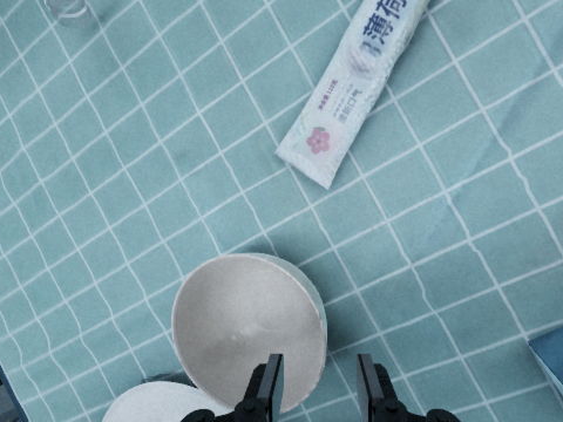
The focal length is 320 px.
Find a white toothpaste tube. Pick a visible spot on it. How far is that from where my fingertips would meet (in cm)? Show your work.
Where the fingertips would meet: at (320, 375), depth ≈ 16.7 cm
White toothpaste tube: at (331, 96), depth ≈ 23.4 cm
Ahead = object depth − fingertip depth = 23.4 − 16.7 = 6.7 cm
Right of the fingertips ≈ 0.8 cm
Down from the fingertips ≈ -17.0 cm
Distance = √(ahead² + right² + down²) = √(6.7² + 0.8² + (-17.0)²) = 18.3 cm
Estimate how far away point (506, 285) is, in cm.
22.9
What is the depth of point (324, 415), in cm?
27.6
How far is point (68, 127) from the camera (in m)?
0.31
